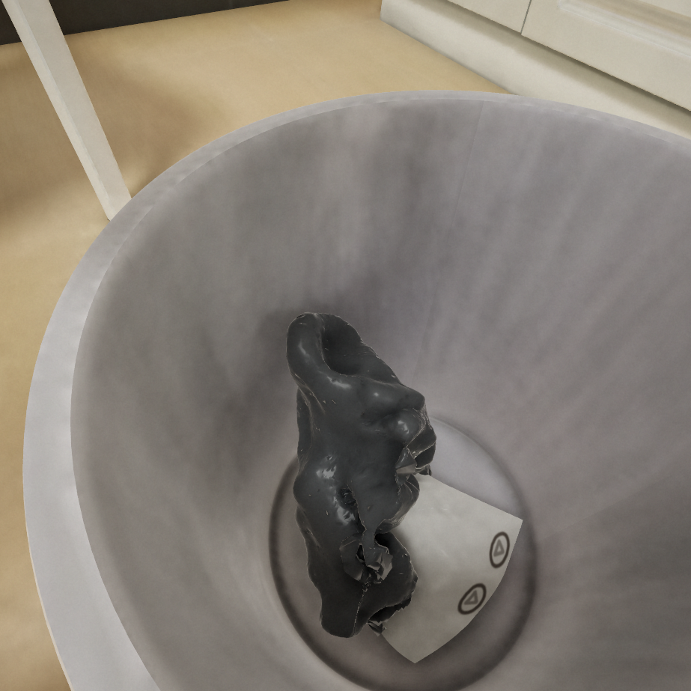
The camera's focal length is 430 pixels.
**Along the viewing direction, how far away is the spot at pixel (9, 28)?**
763 millimeters

**how far away is the spot at pixel (76, 36) from the camera in this shot**
813 millimeters

**Measure how far the spot at pixel (76, 36) and the spot at pixel (39, 227) are from each other.**
603 millimeters

**Estimate how far from the lens the spot at pixel (352, 277) is.**
234 millimeters

**Of the spot at pixel (316, 455) and the spot at pixel (454, 618), which sits deeper in the scene?**
the spot at pixel (454, 618)

